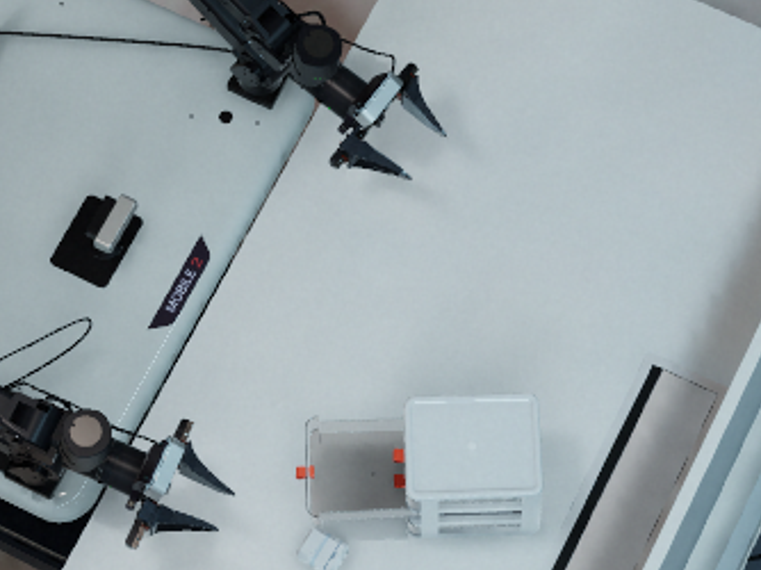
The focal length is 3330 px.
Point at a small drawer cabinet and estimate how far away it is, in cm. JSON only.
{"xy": [431, 470], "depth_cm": 406.1}
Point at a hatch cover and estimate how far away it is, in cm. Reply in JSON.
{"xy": [611, 523], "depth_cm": 418.1}
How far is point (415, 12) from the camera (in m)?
4.520
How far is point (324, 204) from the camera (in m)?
4.394
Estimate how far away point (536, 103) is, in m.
4.452
